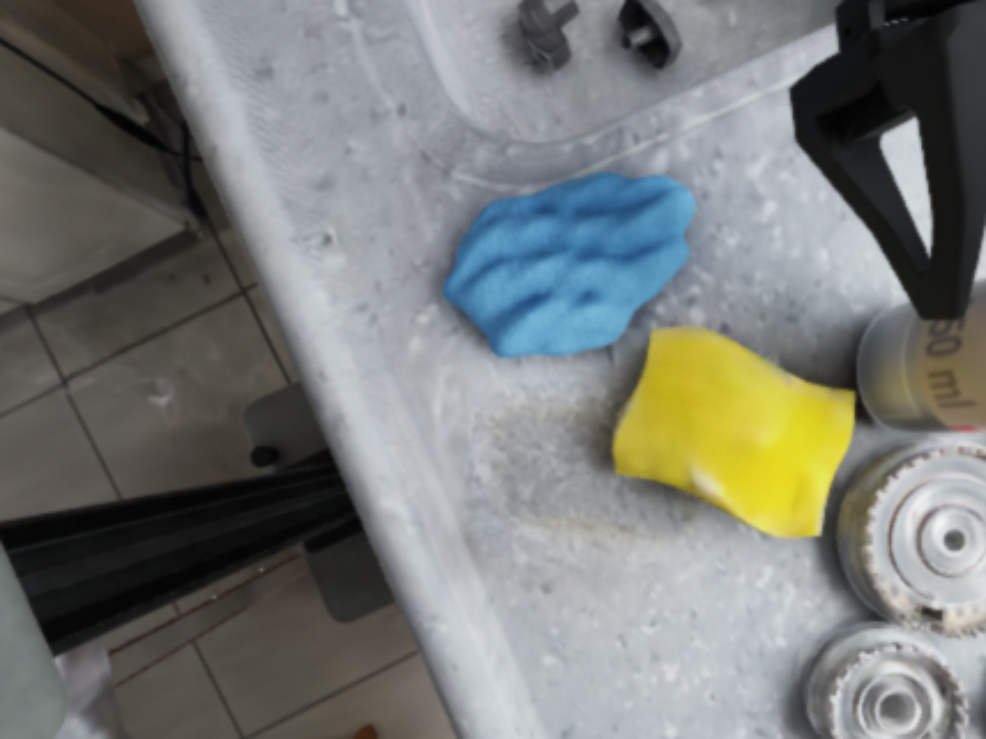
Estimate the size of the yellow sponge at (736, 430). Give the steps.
Actual size ≈ 10.2 cm
Edge pixels: (633, 389), (836, 471)
Size in the image = √((836 − 633)² + (471 − 389)²) = 219 px
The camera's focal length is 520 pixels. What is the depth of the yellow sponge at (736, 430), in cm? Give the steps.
Distance from the camera = focal length × actual size / size in the image = 520 × 10.2 / 219 = 24.2 cm
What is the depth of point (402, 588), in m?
0.25
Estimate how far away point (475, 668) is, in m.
0.25
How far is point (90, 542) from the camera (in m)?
0.41
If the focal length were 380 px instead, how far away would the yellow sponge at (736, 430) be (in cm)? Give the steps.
Distance from the camera = focal length × actual size / size in the image = 380 × 10.2 / 219 = 17.7 cm
